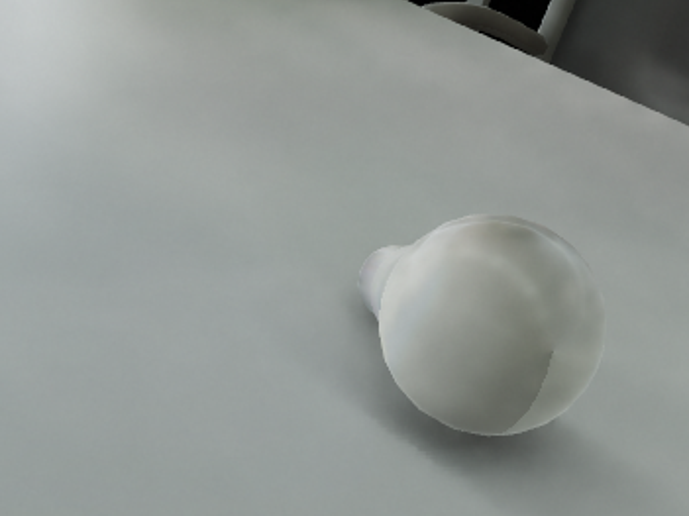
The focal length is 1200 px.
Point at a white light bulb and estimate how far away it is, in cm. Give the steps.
Location: (509, 336)
Endpoints: (387, 364), (598, 284)
Span in pixels = sqrt((598 - 387)**2 + (364 - 284)**2) = 226 px
True span ~ 6.3 cm
Distance from the camera = focal length * true span / span in pixels = 1200 * 6.3 / 226 = 33.5 cm
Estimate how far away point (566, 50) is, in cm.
155.1
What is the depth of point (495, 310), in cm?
32.5
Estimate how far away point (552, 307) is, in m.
0.326
